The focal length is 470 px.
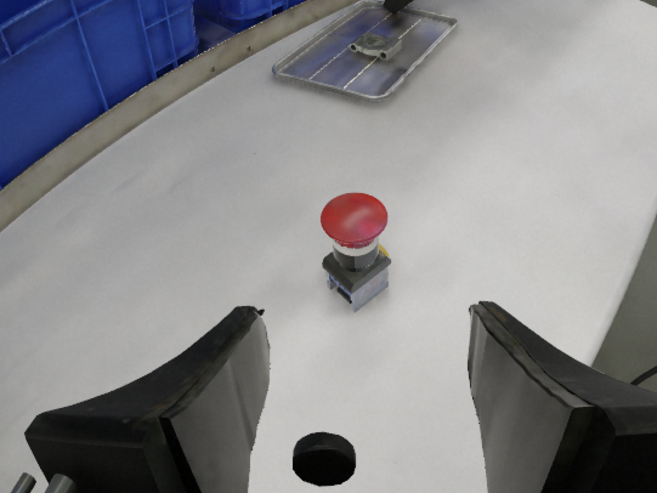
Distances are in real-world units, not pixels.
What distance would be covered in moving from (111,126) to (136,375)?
0.286 meters

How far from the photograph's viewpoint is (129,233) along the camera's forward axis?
1.259 feet

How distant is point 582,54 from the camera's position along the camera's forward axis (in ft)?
1.745

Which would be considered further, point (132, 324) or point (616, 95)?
point (616, 95)

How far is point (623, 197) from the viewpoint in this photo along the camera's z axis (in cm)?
36.8

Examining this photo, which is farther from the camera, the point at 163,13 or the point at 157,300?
the point at 163,13

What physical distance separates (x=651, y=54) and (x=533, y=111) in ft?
1.004

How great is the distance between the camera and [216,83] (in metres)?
0.522

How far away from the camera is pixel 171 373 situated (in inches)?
3.23

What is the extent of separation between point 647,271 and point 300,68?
3.884ft

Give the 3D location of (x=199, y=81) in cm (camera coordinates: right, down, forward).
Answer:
(-15.2, -19.4, 52.3)

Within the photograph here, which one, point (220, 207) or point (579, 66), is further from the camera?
point (579, 66)

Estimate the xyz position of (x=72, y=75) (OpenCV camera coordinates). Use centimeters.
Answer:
(-24.9, -16.6, 39.4)

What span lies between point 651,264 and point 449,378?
1248 mm

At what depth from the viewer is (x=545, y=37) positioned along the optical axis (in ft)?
1.840

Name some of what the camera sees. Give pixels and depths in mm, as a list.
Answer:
- grey metal clamp block (378,45): 517 mm
- silver metal tray (319,54): 539 mm

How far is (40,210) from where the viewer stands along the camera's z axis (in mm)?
416

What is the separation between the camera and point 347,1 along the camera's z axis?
2.094ft
